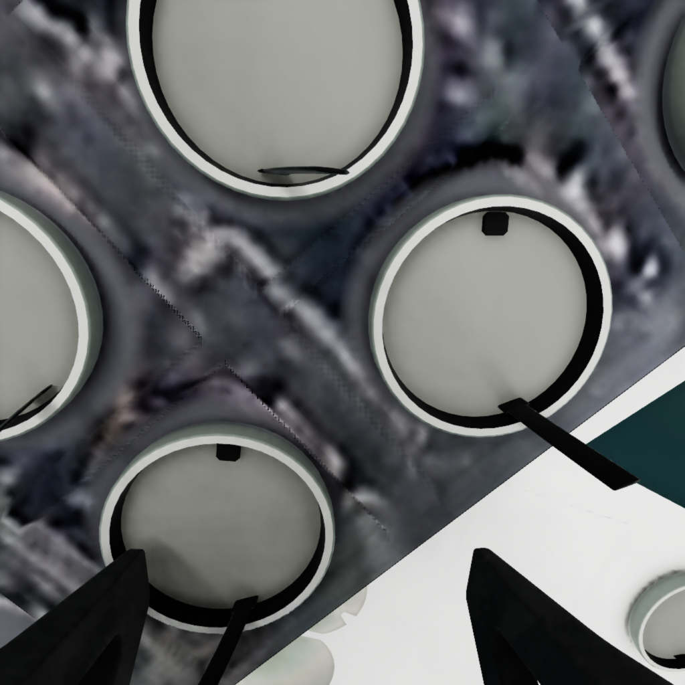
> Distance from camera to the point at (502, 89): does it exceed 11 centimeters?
no
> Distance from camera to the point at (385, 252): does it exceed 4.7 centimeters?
yes
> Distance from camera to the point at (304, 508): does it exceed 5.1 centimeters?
yes
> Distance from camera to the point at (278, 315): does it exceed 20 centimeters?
no
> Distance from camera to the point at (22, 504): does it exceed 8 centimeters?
yes
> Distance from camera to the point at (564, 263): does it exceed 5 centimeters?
yes
